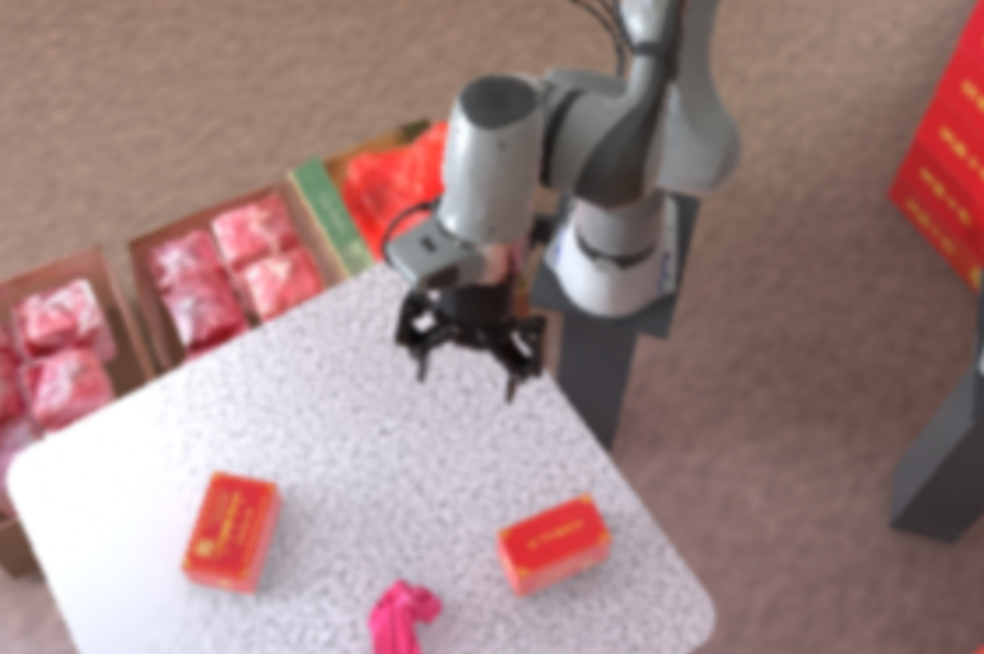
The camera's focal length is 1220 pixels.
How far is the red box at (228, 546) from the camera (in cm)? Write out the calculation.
True size ≈ 12.9 cm
Edge pixels: (216, 587), (249, 479)
Apparent size = √((249 - 216)² + (587 - 479)²) = 113 px
Distance from the camera = focal length · true size / apparent size = 1220 · 12.9 / 113 = 139.3 cm
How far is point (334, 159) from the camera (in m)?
2.263
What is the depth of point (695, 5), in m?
1.369
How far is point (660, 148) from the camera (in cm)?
112.1
